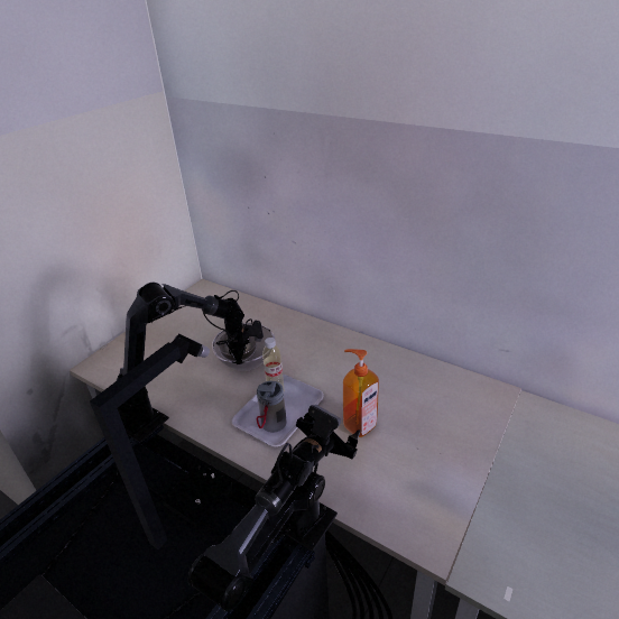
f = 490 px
Operator: Is the orange soap bottle at (362, 395) nearer to the point the photo was taken from than the spot at (190, 402)?
1) Yes
2) No
Robot: 1
Operator: Calculate the distance from the spot at (486, 339) to the flask at (276, 406).
1) 0.7 m
2) 1.3 m
Robot: 1
Operator: depth of the spot at (302, 249)
1) 0.9 m
2) 1.8 m
Robot: 2
Operator: For this photo, is the flask at (276, 406) or the spot at (532, 553) closer to the camera?
1) the flask at (276, 406)
2) the spot at (532, 553)
Robot: 2
Operator: What's the camera's distance to the spot at (486, 339)?
1) 3.1 m
2) 1.5 m
3) 2.2 m
Robot: 2
Operator: Where along the depth axis is the spot at (197, 427), counting from the camera?
1) 0.3 m
2) 0.7 m
3) 1.5 m
4) 3.2 m
Robot: 3
Operator: What's the length of the vector from the spot at (190, 402) to the orange soap bottle at (362, 395)?
1) 0.6 m
2) 0.9 m
Robot: 1
Operator: quick check: the spot at (29, 460) or the spot at (601, 369) closer to cam?
1) the spot at (601, 369)
2) the spot at (29, 460)
Robot: 1
